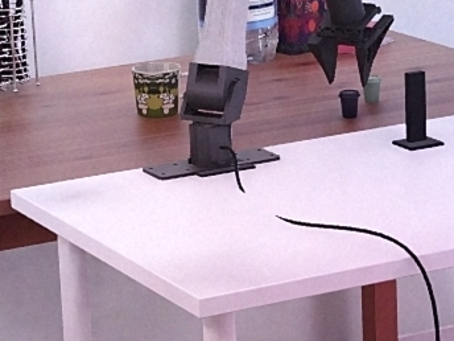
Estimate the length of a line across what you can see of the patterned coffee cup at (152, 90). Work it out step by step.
Real span ≈ 7.6 cm
Opposite edges: (134, 90), (180, 90)
Apparent span = 180 - 134 = 46 px
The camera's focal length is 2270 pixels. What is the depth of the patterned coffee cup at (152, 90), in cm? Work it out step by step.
Depth = focal length × real span / apparent span = 2270 × 7.6 / 46 = 375.0 cm
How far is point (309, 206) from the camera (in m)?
3.100
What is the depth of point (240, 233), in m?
2.990
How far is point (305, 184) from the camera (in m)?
3.215
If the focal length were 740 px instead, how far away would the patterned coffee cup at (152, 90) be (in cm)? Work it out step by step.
Depth = focal length × real span / apparent span = 740 × 7.6 / 46 = 122.3 cm
